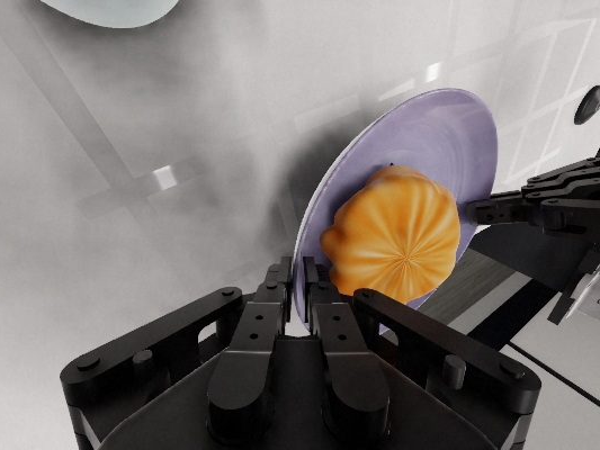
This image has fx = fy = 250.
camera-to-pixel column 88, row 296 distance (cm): 15
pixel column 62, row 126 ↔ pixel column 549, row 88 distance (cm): 49
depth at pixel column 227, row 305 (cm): 10
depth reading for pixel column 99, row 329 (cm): 16
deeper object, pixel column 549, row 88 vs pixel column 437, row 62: pixel column 549, row 88
